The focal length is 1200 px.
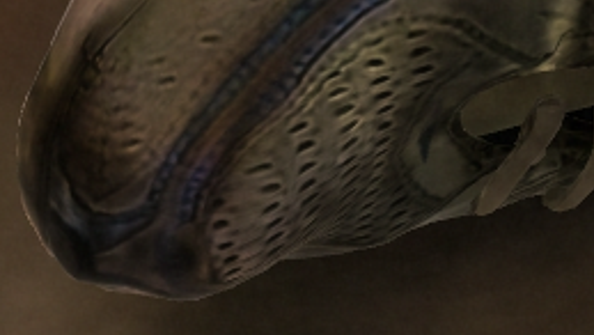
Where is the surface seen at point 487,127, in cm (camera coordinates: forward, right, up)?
(23.0, 3.7, 0.8)

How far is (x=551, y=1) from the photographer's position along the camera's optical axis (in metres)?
0.195

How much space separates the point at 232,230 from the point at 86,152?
27mm

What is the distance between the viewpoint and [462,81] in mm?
201

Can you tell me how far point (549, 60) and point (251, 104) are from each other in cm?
5.4

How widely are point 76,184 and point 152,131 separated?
0.049 feet

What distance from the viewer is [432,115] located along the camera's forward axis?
0.209 metres

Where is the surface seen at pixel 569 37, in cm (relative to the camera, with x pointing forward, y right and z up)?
(20.1, 4.6, 2.2)

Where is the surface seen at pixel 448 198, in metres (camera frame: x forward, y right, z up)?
(0.229, 0.029, -0.006)

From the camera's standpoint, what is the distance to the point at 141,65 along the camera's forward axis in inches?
7.20

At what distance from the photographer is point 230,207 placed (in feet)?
0.636

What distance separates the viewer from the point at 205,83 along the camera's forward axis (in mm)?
184

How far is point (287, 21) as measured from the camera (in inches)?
7.17

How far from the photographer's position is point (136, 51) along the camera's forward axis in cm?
18.3

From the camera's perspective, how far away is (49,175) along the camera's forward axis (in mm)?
194

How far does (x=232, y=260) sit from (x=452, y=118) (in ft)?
0.155
